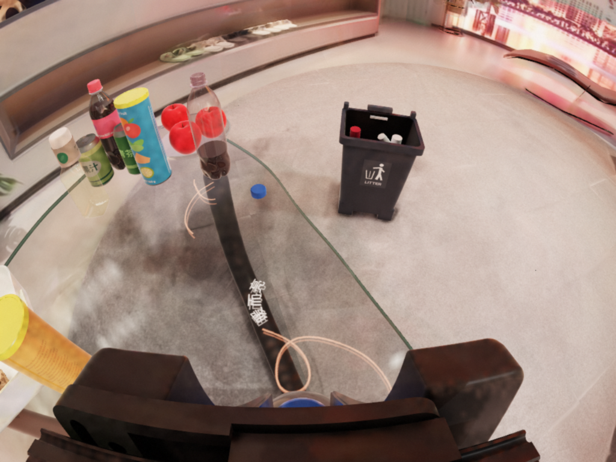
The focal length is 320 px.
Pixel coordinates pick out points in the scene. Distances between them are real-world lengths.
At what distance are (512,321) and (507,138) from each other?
1.20 metres

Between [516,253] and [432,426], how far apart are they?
1194mm

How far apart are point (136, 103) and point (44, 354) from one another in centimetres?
43.8

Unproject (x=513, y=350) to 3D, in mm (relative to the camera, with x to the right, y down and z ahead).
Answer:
(595, 346, 739)

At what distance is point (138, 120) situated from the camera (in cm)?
50.4

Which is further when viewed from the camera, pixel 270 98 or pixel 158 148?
pixel 270 98

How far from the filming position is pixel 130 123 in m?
0.50

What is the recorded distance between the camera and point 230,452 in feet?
0.10

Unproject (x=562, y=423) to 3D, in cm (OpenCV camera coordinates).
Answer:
(71.5, 54.1, 56.6)

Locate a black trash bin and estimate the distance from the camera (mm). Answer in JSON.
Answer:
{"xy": [372, 187], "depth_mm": 974}

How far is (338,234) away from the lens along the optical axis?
1.03 m

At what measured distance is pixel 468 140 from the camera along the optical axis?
146.3 cm

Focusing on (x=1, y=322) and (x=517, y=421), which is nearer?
(x=1, y=322)

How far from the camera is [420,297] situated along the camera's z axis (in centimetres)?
87.3

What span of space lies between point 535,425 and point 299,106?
5.724ft

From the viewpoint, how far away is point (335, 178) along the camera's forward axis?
1.23 metres

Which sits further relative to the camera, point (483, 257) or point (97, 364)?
point (483, 257)

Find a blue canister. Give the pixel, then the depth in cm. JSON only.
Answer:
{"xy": [144, 139], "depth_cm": 53.6}

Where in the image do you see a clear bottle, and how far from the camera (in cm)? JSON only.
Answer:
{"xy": [95, 203], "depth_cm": 53.0}

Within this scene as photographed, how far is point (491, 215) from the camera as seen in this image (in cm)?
109.8
